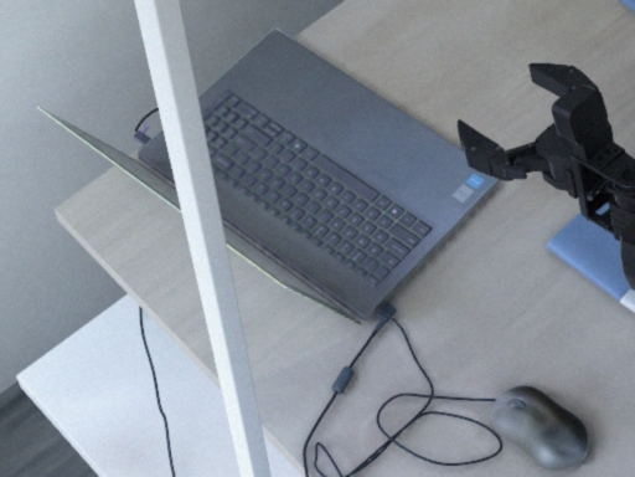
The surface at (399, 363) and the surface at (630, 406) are 26 centimetres apart.
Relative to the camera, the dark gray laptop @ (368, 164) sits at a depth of 220 centimetres.
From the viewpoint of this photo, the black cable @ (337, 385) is 205 centimetres away.
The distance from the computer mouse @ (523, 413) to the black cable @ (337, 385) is 21 centimetres.
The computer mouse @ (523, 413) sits 200 centimetres from the camera.
